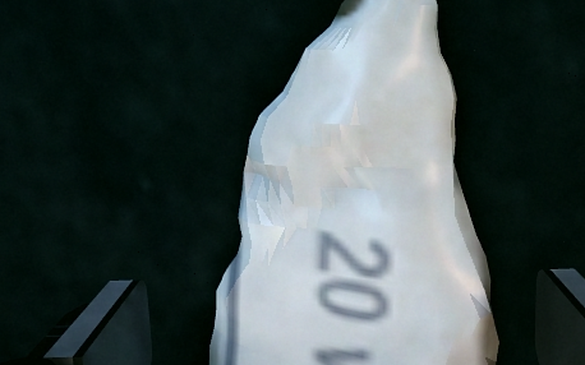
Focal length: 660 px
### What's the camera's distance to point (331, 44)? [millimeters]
The depth is 141 mm.

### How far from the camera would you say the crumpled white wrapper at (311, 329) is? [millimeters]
The crumpled white wrapper at (311, 329) sits about 153 mm away.

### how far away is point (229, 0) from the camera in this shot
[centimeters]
Approximately 15.3 cm.

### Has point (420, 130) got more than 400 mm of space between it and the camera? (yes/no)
no

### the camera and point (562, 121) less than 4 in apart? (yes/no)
no

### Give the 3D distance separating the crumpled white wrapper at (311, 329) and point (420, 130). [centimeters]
Around 5.2 cm, point to point.

